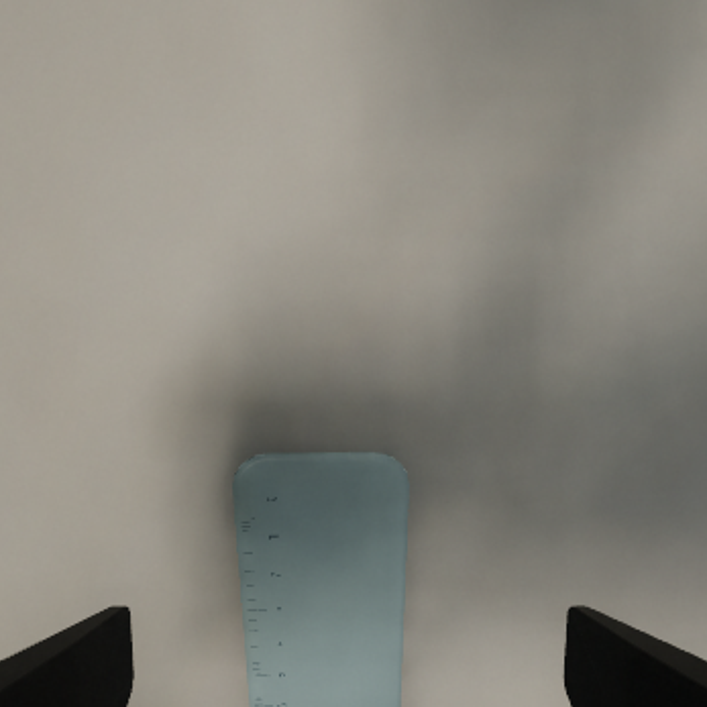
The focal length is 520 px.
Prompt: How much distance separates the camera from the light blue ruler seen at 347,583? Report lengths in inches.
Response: 4.8 inches

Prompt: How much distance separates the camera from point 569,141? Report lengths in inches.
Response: 3.6 inches

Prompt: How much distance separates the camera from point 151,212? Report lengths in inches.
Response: 3.6 inches

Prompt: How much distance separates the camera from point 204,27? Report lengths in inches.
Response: 3.2 inches

